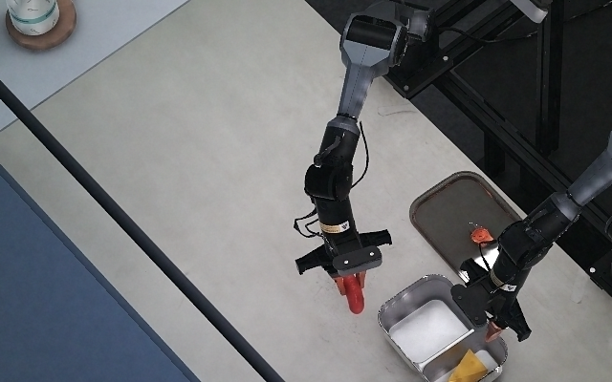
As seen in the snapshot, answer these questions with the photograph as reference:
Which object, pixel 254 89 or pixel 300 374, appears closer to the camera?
pixel 300 374

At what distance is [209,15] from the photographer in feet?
14.831

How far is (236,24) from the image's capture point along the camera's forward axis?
4.506 metres

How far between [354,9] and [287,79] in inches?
40.14

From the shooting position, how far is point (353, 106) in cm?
397.2

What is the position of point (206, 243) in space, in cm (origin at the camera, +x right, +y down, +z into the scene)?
(-17.5, 9.1, 426.8)

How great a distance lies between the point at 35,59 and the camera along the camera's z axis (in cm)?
448.8

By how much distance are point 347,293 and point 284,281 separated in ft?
0.555

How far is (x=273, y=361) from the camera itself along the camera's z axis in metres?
4.138

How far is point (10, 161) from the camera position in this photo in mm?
4383

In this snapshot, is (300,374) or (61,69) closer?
(300,374)

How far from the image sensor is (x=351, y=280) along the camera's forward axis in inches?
161.21

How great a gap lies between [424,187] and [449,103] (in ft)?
3.291

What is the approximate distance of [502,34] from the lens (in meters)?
4.471

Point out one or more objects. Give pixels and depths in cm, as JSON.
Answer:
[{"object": "wooden roll holder", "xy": [46, 42], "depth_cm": 448.3}]

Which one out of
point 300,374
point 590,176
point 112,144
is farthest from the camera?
point 112,144

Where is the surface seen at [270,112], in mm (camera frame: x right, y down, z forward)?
(-65, -143, 4401)

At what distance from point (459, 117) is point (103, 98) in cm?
107.6
